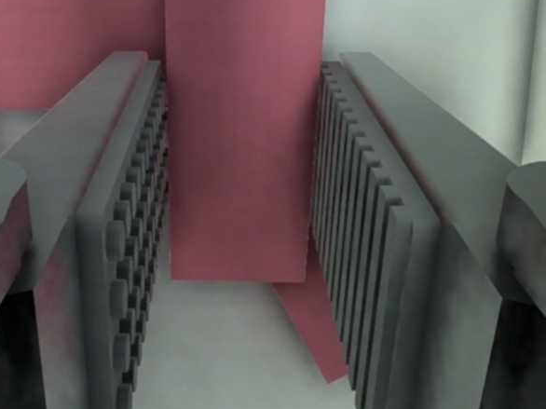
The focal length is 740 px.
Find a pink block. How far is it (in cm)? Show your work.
Position in the image: (264, 88)
Endpoints: (167, 117), (316, 117)
Size in the image = 316 - 167 = 149 px
True size ≈ 2.0 cm
Distance = focal length · true size / size in the image = 740 · 2.0 / 149 = 9.9 cm
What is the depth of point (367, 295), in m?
0.06
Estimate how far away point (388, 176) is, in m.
0.06
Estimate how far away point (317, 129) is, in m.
0.10
